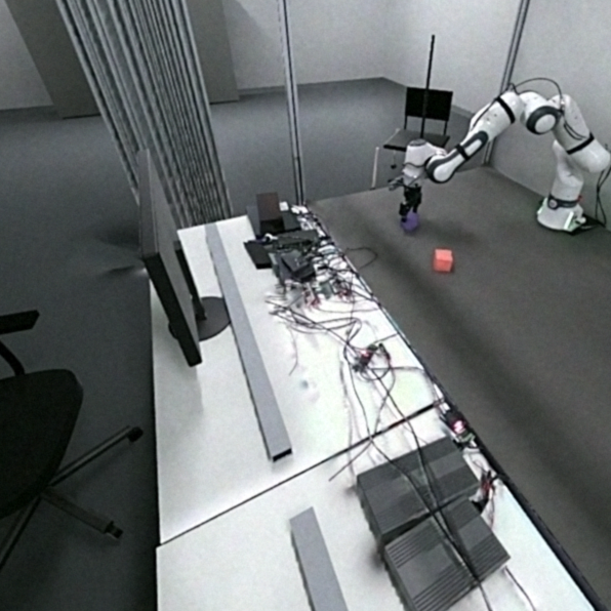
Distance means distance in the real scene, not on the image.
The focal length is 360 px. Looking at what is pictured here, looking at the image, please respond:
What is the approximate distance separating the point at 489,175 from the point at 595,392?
4.609ft

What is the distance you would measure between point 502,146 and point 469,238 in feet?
2.787

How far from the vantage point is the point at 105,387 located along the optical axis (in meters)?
2.087

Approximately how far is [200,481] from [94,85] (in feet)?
7.253

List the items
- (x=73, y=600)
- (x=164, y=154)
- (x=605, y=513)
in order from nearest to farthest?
1. (x=605, y=513)
2. (x=73, y=600)
3. (x=164, y=154)

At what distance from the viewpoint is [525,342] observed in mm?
1053

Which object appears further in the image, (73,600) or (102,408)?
(102,408)

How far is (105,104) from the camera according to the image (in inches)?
85.94

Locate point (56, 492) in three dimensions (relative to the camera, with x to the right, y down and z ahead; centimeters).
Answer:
(-85.7, 63.3, 163.0)

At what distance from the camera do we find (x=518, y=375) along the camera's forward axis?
0.983 metres

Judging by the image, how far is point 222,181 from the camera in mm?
2724

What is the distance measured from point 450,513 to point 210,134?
2.588 m

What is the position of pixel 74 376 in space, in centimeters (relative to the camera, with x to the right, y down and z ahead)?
(-79.1, 21.4, 152.5)

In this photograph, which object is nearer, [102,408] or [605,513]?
[605,513]

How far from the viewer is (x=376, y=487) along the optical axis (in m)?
0.808

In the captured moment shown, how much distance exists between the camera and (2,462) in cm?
133.2

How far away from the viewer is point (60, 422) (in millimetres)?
1399
